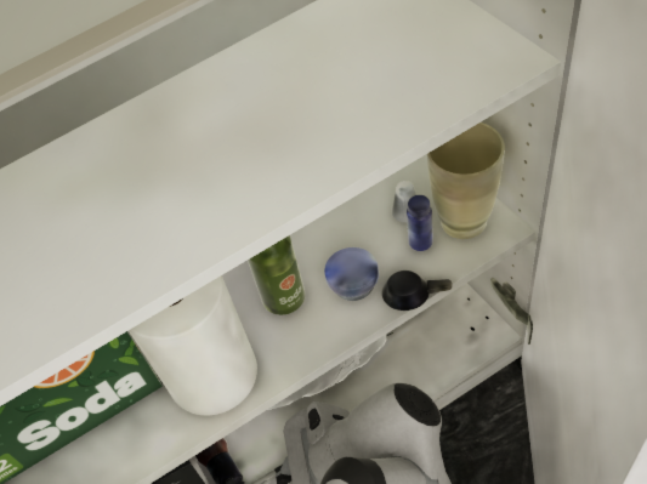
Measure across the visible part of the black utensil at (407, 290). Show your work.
Actual span ≈ 8.3 cm
Opposite edges: (382, 290), (447, 290)
Apparent span = 447 - 382 = 65 px
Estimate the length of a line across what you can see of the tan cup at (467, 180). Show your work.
Actual span ≈ 8.3 cm
Opposite edges: (430, 180), (500, 180)
Apparent span = 500 - 430 = 70 px
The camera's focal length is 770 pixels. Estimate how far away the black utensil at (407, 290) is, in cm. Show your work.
Distance from the camera = focal length * actual span / apparent span = 770 * 8.3 / 65 = 98.3 cm
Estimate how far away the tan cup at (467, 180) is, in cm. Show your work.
Distance from the camera = focal length * actual span / apparent span = 770 * 8.3 / 70 = 91.3 cm
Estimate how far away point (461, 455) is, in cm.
165.6
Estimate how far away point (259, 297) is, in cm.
103.2
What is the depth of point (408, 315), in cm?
98.2
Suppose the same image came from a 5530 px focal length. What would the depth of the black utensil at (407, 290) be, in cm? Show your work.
Distance from the camera = focal length * actual span / apparent span = 5530 * 8.3 / 65 = 706.1 cm
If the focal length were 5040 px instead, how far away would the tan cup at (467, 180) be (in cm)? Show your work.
Distance from the camera = focal length * actual span / apparent span = 5040 * 8.3 / 70 = 597.6 cm
